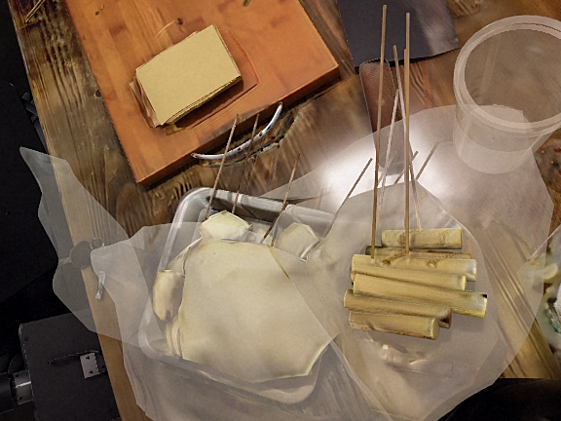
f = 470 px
Q: Find the distance between the translucent bag at pixel (x=232, y=359) and the camera. Roughly is fine.
A: 39 cm
Q: Find the distance between point (x=17, y=337) and the camera. Roughly is fine.
A: 136 cm
Q: Find the distance between the skewered pale food at pixel (x=224, y=214) and the camera. Roughly is fine.
A: 48 cm
Q: Find the distance between the yellow tofu skin sheet at pixel (x=182, y=67) and the camera. Roughly is fine.
A: 53 cm
Q: Find the distance between the skewered tofu rolls at pixel (x=389, y=293) and the camera. Roughly is fine.
A: 37 cm
